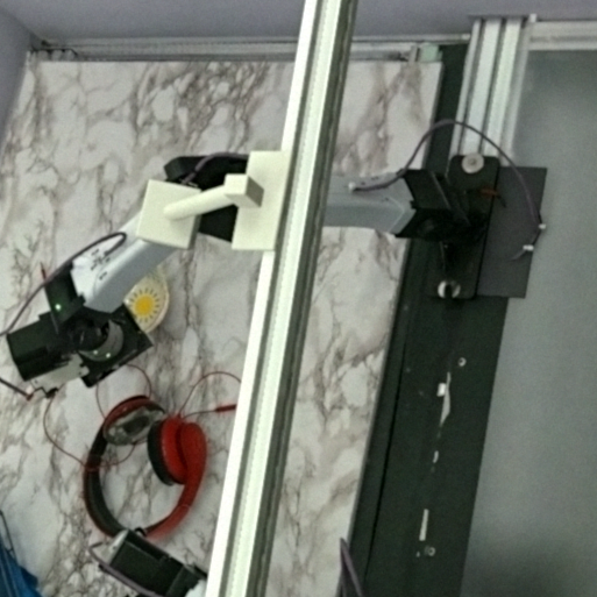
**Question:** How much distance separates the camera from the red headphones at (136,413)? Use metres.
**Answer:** 2.31

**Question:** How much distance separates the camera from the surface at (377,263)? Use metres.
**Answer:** 2.31

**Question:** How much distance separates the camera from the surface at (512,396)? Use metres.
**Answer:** 2.16

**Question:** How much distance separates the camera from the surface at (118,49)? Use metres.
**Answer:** 2.67

